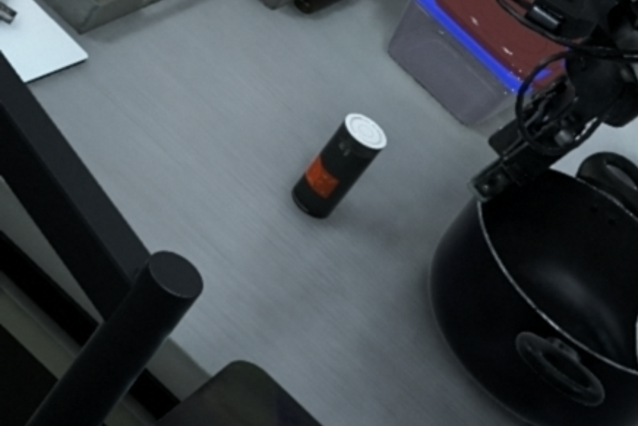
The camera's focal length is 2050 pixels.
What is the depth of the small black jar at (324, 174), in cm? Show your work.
Physical span ~ 3.9 cm
Edges: (311, 164), (348, 192)
Span in the image = sqrt((348 - 311)**2 + (192 - 164)**2) = 46 px
Distance = focal length * physical span / span in the image = 2050 * 3.9 / 46 = 173.8 cm
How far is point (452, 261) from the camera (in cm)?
171.9
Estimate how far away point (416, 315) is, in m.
1.738
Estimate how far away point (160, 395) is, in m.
1.652
